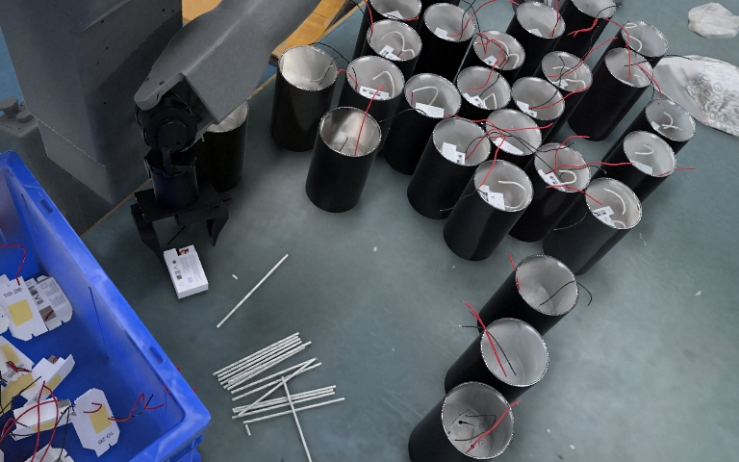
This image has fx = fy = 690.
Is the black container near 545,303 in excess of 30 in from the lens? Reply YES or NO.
YES
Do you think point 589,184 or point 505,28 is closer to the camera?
Point 589,184
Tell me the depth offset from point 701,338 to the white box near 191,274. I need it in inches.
-6.1 in
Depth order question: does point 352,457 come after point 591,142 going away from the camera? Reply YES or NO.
NO
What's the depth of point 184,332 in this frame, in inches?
38.5 in
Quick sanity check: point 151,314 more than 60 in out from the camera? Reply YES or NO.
NO
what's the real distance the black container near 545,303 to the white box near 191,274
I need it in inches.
20.9 in
